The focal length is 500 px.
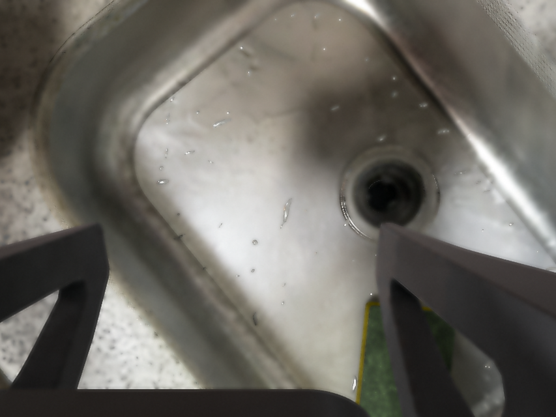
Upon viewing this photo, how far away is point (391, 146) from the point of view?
1.493 ft

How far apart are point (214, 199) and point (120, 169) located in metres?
0.09

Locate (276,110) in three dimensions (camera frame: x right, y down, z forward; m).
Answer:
(-0.001, -0.088, 0.447)

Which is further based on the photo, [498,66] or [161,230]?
[161,230]

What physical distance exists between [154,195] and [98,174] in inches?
1.98

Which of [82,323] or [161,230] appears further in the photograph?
[161,230]

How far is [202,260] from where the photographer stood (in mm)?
443

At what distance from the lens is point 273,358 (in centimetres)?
44.4

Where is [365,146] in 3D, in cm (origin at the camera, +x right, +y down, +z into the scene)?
(7.9, -5.6, 45.3)

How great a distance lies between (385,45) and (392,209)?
15.2 cm

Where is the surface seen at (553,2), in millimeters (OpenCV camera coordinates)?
(169, -126, 309)

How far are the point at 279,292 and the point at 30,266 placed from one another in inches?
14.61

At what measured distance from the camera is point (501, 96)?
15.15 inches

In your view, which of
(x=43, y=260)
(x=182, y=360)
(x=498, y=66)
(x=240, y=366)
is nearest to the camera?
(x=43, y=260)

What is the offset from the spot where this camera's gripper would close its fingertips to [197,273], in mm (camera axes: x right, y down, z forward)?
(-62, 49, 322)

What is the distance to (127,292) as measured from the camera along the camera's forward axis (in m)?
0.31

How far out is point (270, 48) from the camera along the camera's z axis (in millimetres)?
445

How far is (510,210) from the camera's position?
44.8 centimetres

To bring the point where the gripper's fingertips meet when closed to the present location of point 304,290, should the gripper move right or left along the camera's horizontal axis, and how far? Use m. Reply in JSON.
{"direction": "right", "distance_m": 0.032}

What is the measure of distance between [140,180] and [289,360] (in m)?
0.21

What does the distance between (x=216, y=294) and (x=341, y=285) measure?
0.11 m

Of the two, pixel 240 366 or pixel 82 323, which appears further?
pixel 240 366

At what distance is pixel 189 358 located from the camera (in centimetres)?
32.4

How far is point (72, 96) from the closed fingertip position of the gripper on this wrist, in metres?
0.28

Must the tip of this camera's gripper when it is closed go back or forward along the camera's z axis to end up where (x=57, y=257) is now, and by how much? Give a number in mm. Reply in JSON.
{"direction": "back", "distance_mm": 27}

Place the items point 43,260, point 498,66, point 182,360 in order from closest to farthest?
point 43,260
point 182,360
point 498,66

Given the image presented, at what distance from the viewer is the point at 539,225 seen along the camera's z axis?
0.45 meters
